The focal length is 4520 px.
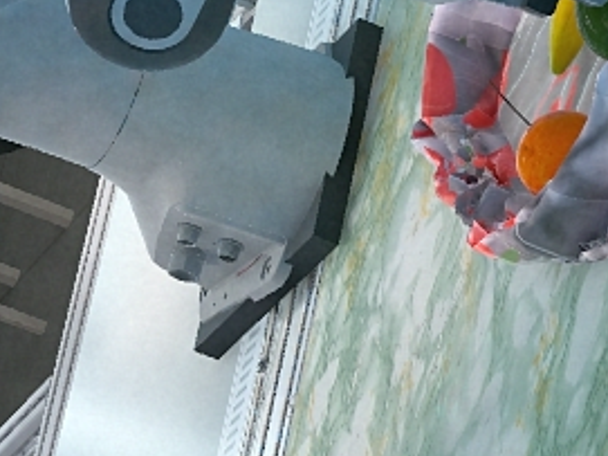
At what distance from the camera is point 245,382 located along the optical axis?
3.026m

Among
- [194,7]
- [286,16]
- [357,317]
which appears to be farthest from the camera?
[286,16]

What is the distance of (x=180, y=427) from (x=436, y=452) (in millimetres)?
541

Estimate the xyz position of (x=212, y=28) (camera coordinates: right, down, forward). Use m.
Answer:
(-0.050, -0.108, 2.433)

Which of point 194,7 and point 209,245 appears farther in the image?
point 209,245

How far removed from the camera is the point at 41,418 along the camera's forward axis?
3.559m

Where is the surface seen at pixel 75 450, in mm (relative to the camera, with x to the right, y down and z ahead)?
(-172, 167, 3382)

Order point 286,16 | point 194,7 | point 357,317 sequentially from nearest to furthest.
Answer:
point 194,7
point 357,317
point 286,16

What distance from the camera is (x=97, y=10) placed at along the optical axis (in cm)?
242.1

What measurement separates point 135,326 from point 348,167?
1.405 ft

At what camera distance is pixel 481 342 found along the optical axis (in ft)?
8.579

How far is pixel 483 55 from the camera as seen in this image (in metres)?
2.756

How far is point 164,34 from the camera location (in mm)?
2427

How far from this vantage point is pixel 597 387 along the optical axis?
2.412 m

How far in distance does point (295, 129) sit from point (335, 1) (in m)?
0.225

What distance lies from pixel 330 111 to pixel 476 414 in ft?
1.436

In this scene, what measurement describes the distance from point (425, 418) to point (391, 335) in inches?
4.98

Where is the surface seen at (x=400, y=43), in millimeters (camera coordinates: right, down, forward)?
(64, -121, 2982)

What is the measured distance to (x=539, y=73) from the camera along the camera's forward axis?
105.43 inches

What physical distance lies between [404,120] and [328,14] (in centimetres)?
26.9

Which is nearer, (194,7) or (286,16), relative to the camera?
(194,7)

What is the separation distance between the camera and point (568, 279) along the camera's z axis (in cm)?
251.5
